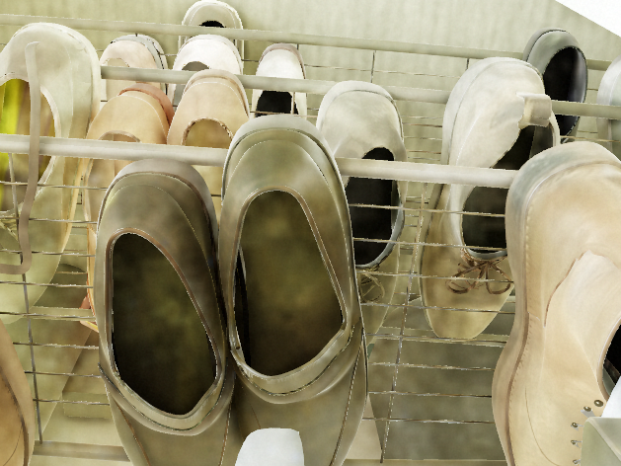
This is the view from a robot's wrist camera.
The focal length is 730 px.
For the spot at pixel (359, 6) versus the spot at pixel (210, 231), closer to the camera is the spot at pixel (210, 231).
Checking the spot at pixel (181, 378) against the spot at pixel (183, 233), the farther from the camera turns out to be the spot at pixel (181, 378).
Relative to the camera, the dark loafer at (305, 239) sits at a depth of 50.0 centimeters.
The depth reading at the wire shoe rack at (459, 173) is 51.0 centimeters.
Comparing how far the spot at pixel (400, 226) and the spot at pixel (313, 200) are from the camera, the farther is the spot at pixel (400, 226).
